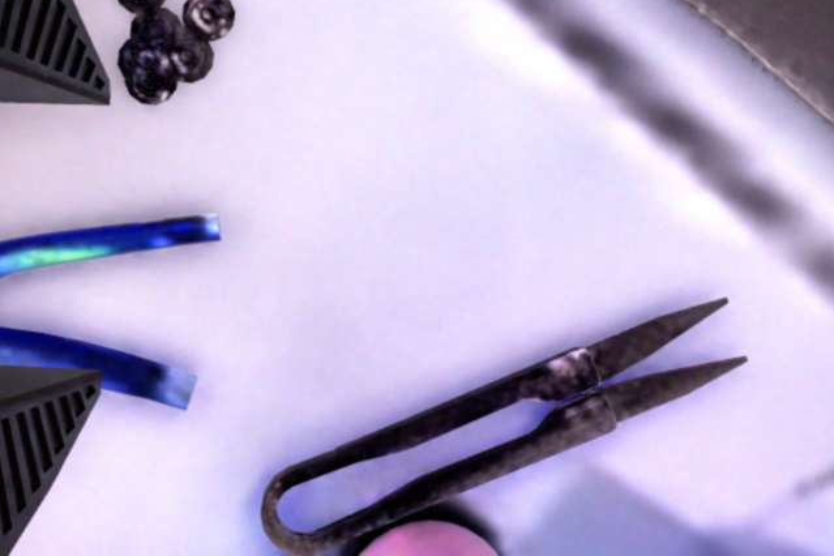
fingers closest to pixel [708, 7] or the black scissors = black scissors
Wrist image vertical direction from the gripper's centerline for pixel [129, 383] = down
gripper advance needed to reach pixel [129, 383] (cm) = 2
end effector centering move for pixel [182, 398] (cm; positive means right and down) = [2, 3]
